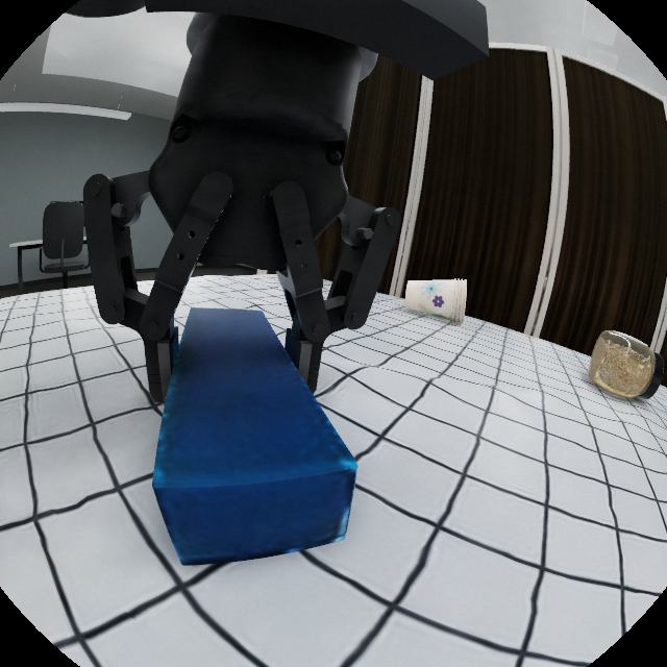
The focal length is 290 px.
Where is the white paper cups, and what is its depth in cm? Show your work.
Pixel: (433, 301)
Edges: (428, 315), (431, 280)
Span in the image = √((431 − 428)² + (315 − 280)²) = 35 px
Actual span ≈ 5.7 cm
Depth = focal length × actual span / span in the image = 290 × 5.7 / 35 = 47.2 cm
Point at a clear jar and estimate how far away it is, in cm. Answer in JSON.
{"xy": [620, 355], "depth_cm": 21.1}
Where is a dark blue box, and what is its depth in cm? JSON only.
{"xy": [226, 497], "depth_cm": 5.8}
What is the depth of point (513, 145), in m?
0.66
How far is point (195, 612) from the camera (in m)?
0.04
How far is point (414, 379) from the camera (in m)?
0.20
